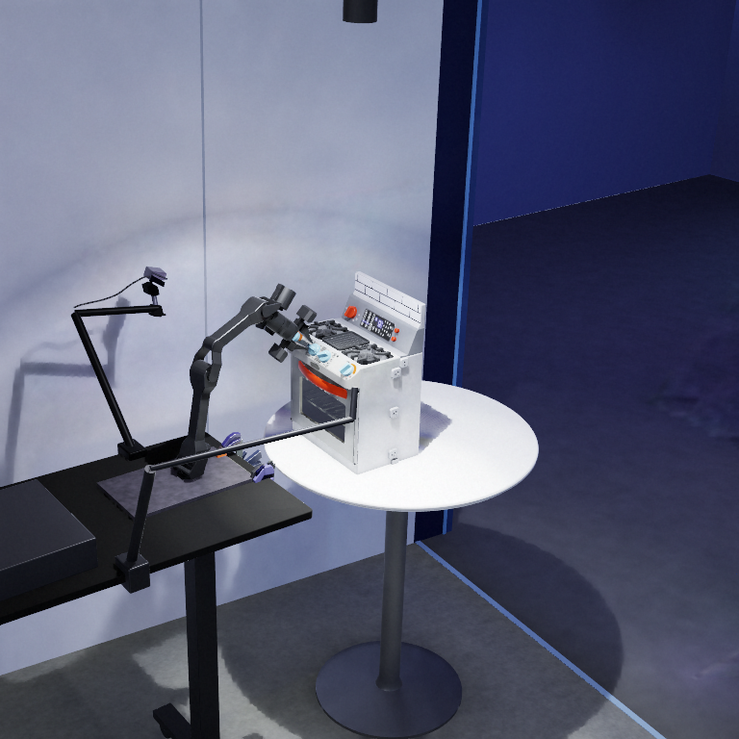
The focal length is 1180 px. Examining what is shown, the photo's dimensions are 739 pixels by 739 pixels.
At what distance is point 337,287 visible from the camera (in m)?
4.501

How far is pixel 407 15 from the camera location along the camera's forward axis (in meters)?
4.223

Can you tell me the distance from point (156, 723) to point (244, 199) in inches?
73.56

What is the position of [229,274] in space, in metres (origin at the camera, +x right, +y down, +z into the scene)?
(-0.504, -0.341, 4.227)

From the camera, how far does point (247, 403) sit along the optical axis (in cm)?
447.9

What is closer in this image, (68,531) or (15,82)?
(68,531)

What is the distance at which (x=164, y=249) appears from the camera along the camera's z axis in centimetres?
405.2

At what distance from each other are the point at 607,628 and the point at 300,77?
8.063ft

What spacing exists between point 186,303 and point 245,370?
1.275 feet

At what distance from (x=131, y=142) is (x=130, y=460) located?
1060mm

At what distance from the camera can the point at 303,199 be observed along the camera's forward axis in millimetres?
4276

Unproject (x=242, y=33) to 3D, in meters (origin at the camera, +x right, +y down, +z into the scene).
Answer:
(-0.424, -1.119, 3.911)

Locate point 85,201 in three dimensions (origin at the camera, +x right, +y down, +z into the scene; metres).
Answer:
(-0.928, -0.548, 3.836)

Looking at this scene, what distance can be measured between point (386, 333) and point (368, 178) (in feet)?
3.024

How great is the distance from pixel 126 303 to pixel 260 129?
2.495ft

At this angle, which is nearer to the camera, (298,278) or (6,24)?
(6,24)

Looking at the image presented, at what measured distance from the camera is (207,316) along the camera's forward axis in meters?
4.242

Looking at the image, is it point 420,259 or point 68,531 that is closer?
point 68,531

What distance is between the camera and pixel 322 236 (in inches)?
172.41

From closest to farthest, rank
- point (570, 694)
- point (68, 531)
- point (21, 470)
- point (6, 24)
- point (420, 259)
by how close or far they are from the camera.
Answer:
point (68, 531), point (6, 24), point (21, 470), point (570, 694), point (420, 259)

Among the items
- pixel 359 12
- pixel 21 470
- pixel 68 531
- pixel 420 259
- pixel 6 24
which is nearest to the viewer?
pixel 359 12

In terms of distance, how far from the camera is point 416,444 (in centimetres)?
375.9

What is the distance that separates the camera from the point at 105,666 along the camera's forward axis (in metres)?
4.402
